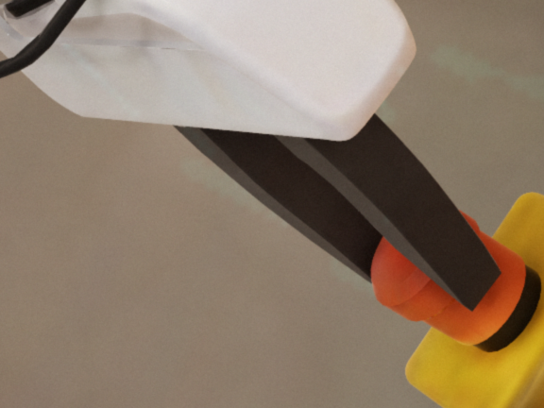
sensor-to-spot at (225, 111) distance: 95cm
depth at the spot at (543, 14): 142cm
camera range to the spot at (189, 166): 145cm
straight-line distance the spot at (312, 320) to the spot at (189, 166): 10cm
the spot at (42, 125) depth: 143cm
